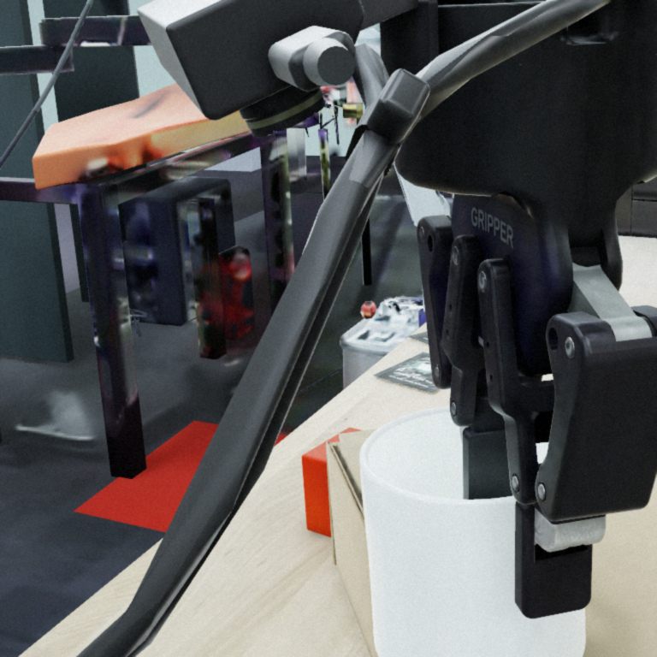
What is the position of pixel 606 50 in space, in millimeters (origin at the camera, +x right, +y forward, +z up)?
(66, 252, 66)

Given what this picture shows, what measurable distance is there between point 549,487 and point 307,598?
352 millimetres

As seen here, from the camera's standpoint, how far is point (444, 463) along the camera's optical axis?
409 millimetres

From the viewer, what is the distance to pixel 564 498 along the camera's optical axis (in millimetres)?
266

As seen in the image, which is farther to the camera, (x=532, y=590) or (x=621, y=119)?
(x=532, y=590)

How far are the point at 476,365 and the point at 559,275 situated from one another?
2.85 inches

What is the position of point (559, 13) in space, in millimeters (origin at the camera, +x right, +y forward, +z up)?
(40, 184, 55)

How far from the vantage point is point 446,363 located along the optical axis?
356 mm

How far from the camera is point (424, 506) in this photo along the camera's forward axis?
337 millimetres

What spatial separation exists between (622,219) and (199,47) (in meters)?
1.23

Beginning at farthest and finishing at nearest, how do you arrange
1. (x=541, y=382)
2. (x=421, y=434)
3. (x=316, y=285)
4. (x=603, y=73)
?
(x=421, y=434) > (x=541, y=382) > (x=603, y=73) > (x=316, y=285)

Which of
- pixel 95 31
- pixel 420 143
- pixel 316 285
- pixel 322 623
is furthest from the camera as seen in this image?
pixel 95 31

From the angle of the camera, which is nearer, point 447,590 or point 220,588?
point 447,590

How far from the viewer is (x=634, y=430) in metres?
0.26

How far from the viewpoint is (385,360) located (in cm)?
96.2

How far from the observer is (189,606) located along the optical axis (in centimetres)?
59.4

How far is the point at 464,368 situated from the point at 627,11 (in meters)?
0.12

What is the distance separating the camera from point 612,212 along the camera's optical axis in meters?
0.27

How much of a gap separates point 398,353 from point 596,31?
72.9cm

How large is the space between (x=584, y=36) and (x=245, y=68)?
0.10 meters

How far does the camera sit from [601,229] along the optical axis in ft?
0.87

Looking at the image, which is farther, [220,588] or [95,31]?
[95,31]

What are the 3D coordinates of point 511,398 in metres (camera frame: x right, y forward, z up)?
(0.049, 0.287, -0.019)
